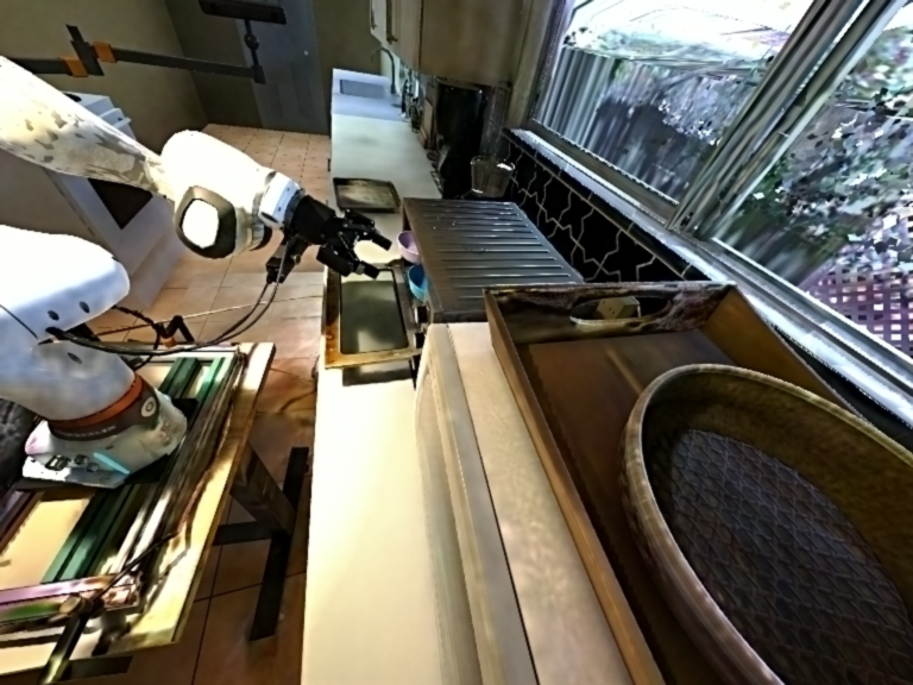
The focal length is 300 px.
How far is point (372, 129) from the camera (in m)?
2.044
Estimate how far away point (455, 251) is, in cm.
58.0
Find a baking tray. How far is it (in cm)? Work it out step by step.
Position in the image: (376, 190)
Endpoints: (335, 194), (399, 196)
Size in pixels = √((399 - 335)² + (196 - 194)²) = 64 px
Actual size ≈ 26.2 cm
Depth = focal length · actual size / size in pixels = 300 · 26.2 / 64 = 122.8 cm
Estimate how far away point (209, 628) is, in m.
0.996
